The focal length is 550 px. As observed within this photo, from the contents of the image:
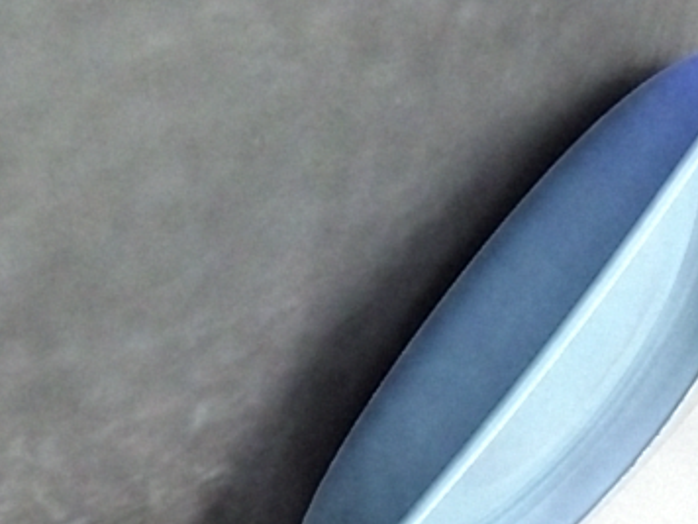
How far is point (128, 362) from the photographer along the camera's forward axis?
0.06 meters

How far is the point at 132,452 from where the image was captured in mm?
66

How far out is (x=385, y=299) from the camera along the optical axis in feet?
0.26

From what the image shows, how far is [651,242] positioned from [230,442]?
118mm

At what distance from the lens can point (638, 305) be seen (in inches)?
6.04

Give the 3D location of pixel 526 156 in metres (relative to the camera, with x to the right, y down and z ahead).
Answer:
(0.028, -0.017, 0.083)

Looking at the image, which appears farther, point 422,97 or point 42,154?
point 422,97

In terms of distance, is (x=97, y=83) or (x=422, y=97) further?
(x=422, y=97)

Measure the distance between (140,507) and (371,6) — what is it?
7.5 centimetres

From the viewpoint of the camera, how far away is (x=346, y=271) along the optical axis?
7.1 centimetres

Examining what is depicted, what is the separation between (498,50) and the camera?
2.65 inches

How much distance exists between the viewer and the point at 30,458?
0.06m

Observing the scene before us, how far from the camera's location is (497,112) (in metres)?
0.07

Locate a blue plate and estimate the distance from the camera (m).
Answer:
(473, 517), 0.169 m

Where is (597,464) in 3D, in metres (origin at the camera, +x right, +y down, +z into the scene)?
(0.104, 0.083, 0.201)

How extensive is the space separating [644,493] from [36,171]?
2.812 feet

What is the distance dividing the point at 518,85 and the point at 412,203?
0.077ft
